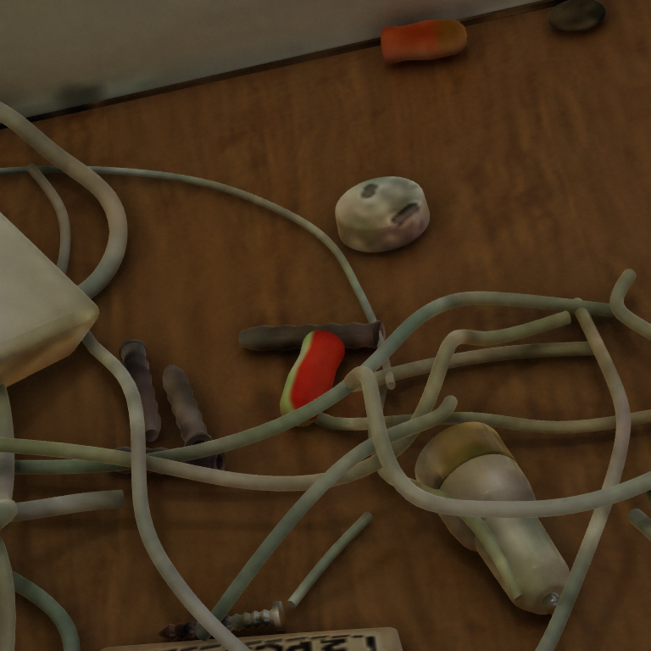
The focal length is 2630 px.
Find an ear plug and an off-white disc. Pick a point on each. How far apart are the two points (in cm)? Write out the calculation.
Ear plug: at (446, 41), depth: about 79.2 cm
Off-white disc: at (391, 206), depth: about 72.6 cm
Gap in the image plane: about 5.5 cm
Depth gap = 79.2 - 72.6 = 6.6 cm
Straight-line distance = sqrt(gap in the image plane^2 + depth gap^2) = sqrt(5.5^2 + 6.6^2) = 8.6 cm
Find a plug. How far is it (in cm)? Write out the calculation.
Position in the image: (462, 461)
Edge pixels: (416, 461), (516, 461)
Span in pixels = 516 - 416 = 100 px
Physical span: about 2.4 cm
Distance from the camera = focal length * physical span / span in pixels = 2630 * 2.4 / 100 = 63.1 cm
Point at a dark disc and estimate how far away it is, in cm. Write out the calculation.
Position in the image: (560, 19)
Edge pixels: (547, 16), (605, 16)
Span in pixels = 605 - 547 = 58 px
Physical span: about 1.8 cm
Distance from the camera = focal length * physical span / span in pixels = 2630 * 1.8 / 58 = 81.6 cm
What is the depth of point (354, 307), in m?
0.709
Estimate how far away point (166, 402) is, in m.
0.692
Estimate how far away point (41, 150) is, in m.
0.780
